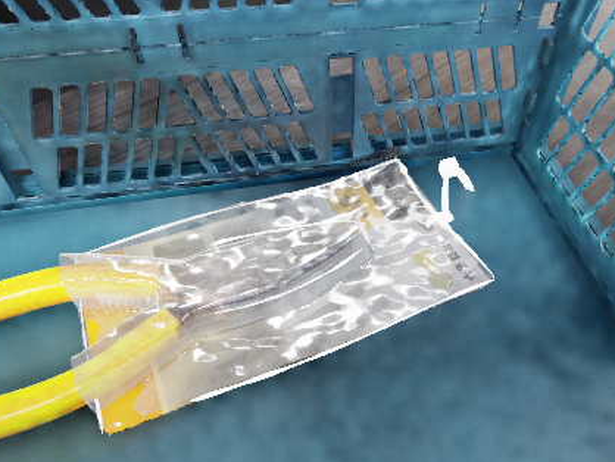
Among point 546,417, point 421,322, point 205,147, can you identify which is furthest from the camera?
point 205,147

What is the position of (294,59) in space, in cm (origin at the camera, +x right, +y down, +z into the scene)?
(-0.4, -5.9, 18.2)

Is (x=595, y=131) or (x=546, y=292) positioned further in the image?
(x=595, y=131)

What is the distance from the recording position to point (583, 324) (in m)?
0.173

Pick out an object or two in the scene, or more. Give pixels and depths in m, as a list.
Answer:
- yellow pliers (150, 333): 0.160 m

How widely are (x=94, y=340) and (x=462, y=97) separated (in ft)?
0.519

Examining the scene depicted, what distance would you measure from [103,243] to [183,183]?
0.037m

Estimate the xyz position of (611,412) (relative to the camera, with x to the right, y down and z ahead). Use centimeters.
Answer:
(9.3, 5.6, 15.3)

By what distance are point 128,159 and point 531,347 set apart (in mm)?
158

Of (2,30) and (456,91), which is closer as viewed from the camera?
(2,30)

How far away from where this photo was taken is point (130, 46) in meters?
0.171

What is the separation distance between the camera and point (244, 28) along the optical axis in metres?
0.172

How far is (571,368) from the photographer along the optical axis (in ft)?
0.534

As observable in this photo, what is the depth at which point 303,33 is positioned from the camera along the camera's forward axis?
175 millimetres

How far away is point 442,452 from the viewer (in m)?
0.148

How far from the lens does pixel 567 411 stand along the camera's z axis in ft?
0.504

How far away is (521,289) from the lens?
0.184 metres

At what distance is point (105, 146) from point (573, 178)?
19.4cm
